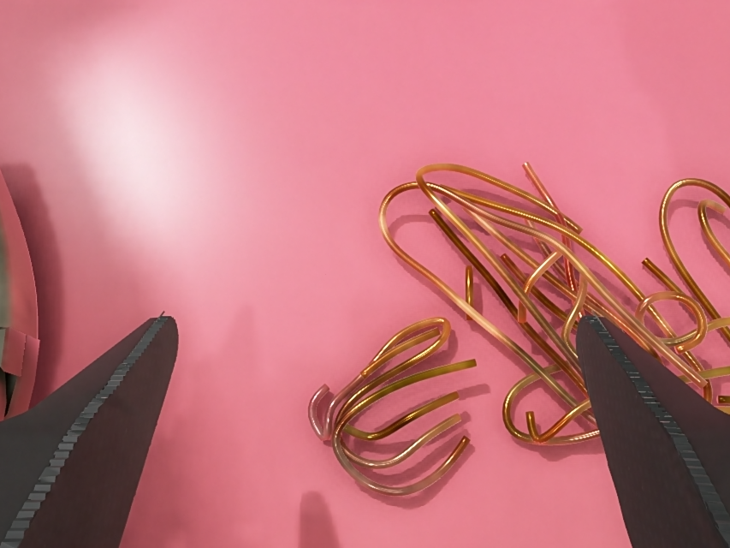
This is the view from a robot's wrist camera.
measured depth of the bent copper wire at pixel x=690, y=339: 0.13 m
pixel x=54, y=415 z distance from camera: 0.08 m
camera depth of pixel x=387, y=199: 0.15 m
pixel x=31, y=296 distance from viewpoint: 0.14 m
